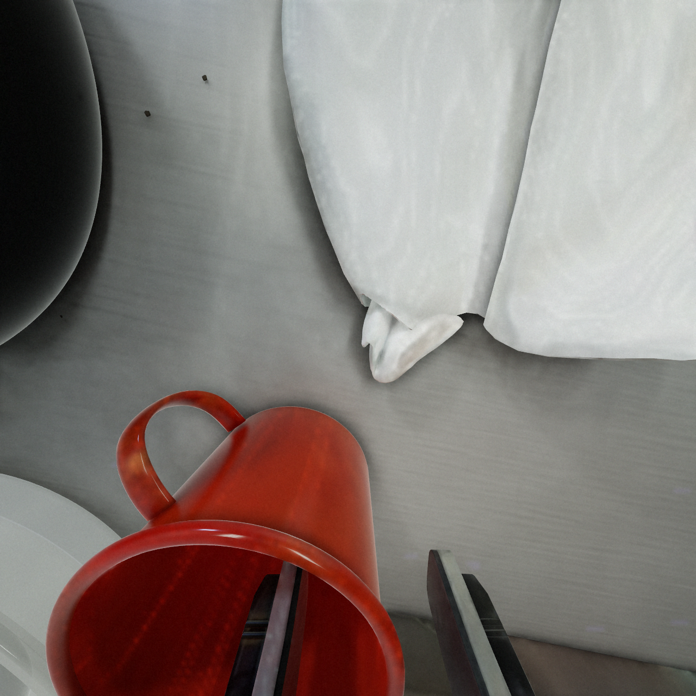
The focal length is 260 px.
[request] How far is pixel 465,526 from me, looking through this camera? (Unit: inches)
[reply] It's about 5.9 inches away.
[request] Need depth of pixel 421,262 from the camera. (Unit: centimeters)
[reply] Close to 10.1 centimeters.
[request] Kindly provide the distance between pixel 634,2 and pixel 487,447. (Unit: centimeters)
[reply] Just about 16.5 centimeters.
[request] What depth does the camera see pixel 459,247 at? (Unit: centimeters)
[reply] The camera is 10.3 centimeters from pixel 459,247.
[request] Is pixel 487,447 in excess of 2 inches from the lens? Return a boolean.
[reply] true
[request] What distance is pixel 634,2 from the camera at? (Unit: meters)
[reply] Depth: 0.074 meters.
